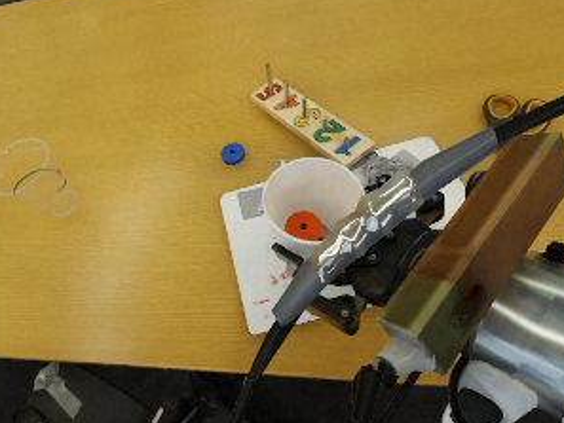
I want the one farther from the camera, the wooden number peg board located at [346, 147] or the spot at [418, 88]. the spot at [418, 88]
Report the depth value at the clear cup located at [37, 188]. 41.3 cm
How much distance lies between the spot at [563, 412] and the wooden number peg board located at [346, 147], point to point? 34.4 cm
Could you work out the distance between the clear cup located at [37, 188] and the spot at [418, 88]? 57.3 cm
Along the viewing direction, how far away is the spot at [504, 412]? 22.6 cm
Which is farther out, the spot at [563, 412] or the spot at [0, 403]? the spot at [0, 403]
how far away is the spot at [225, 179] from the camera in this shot 50.8 cm
